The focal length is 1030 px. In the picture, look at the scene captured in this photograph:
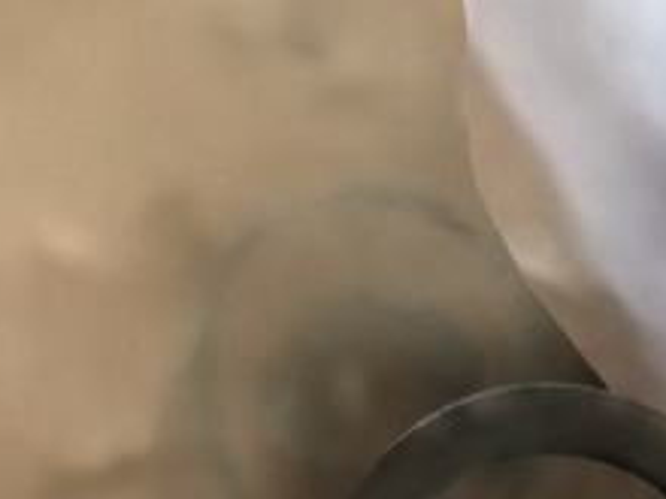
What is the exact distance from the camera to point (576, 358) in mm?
156

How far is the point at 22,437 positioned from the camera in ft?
0.547

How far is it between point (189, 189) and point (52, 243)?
0.023 metres

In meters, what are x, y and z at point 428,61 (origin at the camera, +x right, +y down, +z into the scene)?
(0.015, -0.029, 0.164)

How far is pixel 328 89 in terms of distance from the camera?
165mm

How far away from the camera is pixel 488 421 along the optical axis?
10.0cm

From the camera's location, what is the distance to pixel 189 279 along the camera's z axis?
6.52 inches

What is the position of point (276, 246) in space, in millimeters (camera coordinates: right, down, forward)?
(-8, 0, 164)

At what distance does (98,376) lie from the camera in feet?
0.545

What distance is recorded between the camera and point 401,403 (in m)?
0.159

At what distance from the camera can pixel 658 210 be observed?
105mm

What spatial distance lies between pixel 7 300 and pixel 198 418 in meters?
0.035

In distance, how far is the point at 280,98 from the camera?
16.6cm

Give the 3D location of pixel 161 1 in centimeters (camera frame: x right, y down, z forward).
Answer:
(-2.6, -3.8, 17.0)
